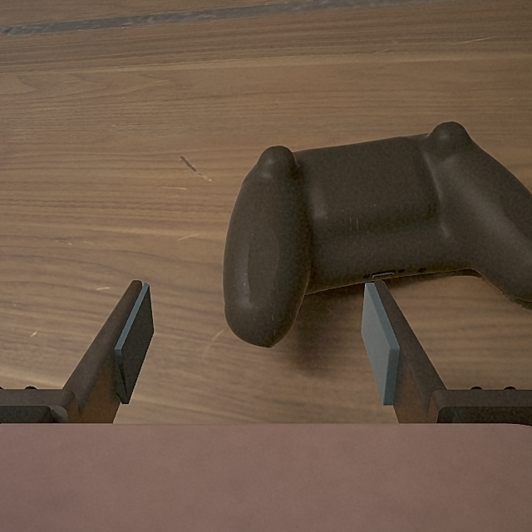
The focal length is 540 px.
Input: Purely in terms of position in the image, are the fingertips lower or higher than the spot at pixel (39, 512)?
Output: higher
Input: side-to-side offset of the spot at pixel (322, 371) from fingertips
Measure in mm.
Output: right: 30 millimetres
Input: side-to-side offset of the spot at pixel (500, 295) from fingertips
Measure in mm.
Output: right: 120 millimetres
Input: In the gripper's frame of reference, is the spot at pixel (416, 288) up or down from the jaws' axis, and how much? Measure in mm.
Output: down: 30 millimetres
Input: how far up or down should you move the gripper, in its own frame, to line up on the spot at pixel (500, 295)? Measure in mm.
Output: down: 28 millimetres
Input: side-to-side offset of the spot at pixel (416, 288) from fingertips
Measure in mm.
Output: right: 81 millimetres
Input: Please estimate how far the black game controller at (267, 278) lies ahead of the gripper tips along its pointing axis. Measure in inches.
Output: 1.3 inches
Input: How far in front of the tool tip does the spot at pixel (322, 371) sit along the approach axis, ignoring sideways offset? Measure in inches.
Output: 1.7 inches
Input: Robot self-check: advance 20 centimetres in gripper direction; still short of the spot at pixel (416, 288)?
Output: no
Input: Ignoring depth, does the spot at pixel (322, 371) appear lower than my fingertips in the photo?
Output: yes
